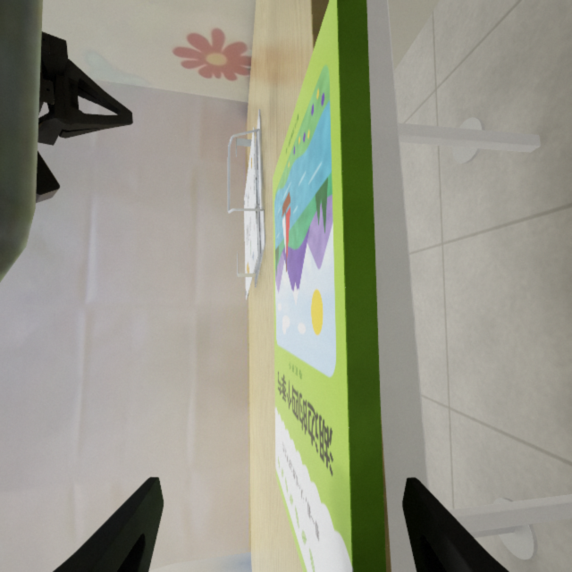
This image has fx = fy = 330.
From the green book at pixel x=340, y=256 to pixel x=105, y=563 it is 0.097 m.
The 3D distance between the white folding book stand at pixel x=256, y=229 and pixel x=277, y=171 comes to 0.215 m.
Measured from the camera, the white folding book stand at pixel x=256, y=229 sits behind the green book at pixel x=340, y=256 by 0.339 m.
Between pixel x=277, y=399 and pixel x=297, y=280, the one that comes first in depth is pixel x=297, y=280.
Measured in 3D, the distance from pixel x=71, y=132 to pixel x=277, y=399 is 0.358 m.
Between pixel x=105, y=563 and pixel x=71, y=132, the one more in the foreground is pixel x=105, y=563.
